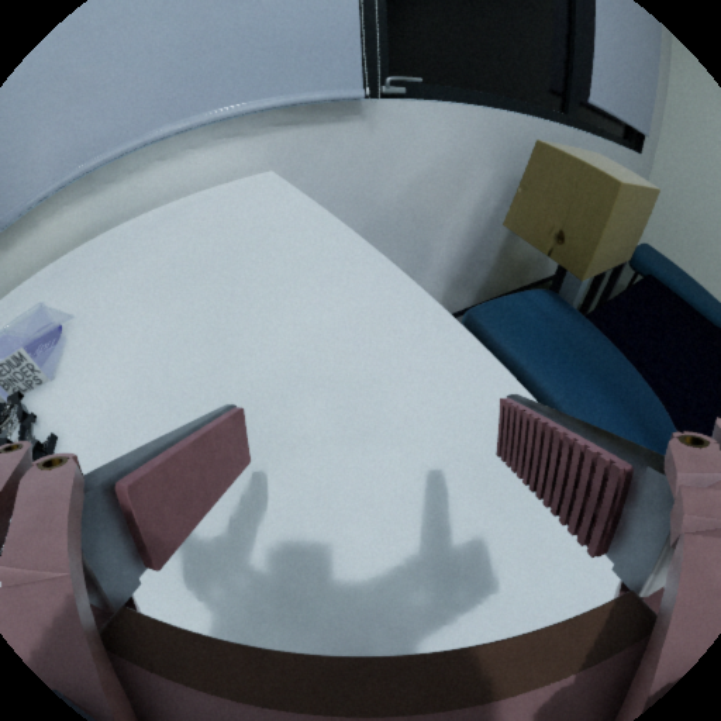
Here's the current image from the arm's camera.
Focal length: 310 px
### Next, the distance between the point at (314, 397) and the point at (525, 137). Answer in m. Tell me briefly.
Roughly 1.235 meters.

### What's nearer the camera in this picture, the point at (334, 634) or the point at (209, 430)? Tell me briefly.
That's the point at (209, 430).

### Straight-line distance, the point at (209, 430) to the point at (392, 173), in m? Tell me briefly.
0.887 meters or so.

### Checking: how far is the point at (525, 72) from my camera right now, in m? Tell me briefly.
About 0.695 meters from the camera.

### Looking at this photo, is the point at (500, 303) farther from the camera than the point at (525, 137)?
Nope.

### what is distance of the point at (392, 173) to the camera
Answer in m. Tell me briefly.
Maybe 0.762 meters.

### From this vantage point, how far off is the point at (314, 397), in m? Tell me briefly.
Maybe 0.186 meters.

